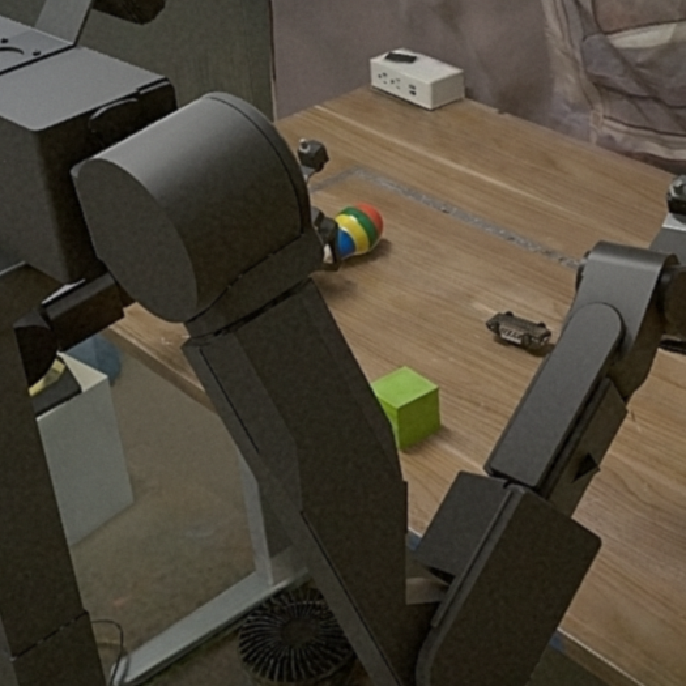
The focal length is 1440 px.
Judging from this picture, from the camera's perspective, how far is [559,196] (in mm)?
1885

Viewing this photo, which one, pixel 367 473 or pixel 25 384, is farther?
pixel 25 384

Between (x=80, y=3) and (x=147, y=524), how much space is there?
1.81 meters

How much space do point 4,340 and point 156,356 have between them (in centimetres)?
58.7

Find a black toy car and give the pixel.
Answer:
[531, 333]

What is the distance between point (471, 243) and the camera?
1799 mm

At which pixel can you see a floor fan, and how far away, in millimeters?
(305, 657), 2309 millimeters

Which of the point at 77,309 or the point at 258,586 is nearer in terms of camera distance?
the point at 77,309

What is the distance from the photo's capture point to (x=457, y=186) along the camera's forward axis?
1.94m

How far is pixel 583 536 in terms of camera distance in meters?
1.01

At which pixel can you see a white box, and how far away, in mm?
(390, 79), 2192 mm

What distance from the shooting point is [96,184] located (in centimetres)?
93.3

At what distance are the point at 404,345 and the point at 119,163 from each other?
2.479ft

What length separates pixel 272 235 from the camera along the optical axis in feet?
3.07

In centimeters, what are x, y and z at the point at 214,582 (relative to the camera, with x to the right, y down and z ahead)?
(-23.1, 43.2, 260.9)

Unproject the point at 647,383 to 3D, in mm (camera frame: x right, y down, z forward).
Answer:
(321, 43, 1513)

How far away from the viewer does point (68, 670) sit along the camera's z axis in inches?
47.84

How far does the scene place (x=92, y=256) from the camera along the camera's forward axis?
1.00 meters

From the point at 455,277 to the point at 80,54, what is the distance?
768 millimetres

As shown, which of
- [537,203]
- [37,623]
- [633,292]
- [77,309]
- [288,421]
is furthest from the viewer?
[537,203]
